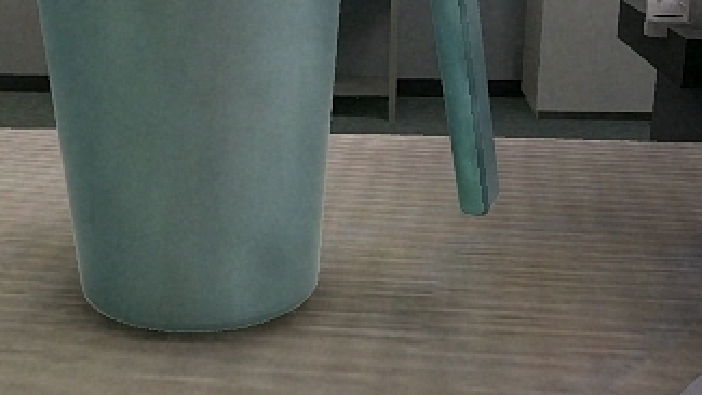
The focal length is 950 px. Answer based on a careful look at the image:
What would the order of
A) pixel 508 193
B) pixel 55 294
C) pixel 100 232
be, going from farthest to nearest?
pixel 508 193, pixel 55 294, pixel 100 232

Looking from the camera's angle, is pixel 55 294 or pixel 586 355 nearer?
pixel 586 355

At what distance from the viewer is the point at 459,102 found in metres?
0.213

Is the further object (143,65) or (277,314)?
(277,314)

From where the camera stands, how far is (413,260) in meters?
0.283

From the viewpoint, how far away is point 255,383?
21.1 cm

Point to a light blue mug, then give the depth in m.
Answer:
(139, 67), 0.205 m

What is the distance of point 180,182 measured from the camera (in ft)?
0.705

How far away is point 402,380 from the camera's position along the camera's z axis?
21.4cm

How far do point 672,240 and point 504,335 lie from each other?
0.304ft

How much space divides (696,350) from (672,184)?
140mm

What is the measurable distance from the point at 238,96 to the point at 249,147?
1.3 cm

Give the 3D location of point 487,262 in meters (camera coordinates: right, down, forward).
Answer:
(0.039, 0.019, 0.283)

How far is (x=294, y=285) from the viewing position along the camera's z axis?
24.0 cm

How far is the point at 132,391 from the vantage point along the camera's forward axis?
0.674 feet

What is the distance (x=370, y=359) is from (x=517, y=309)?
0.159 feet

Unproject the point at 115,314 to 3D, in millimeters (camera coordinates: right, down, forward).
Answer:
(-58, 29, 233)

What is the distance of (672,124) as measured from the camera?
620mm
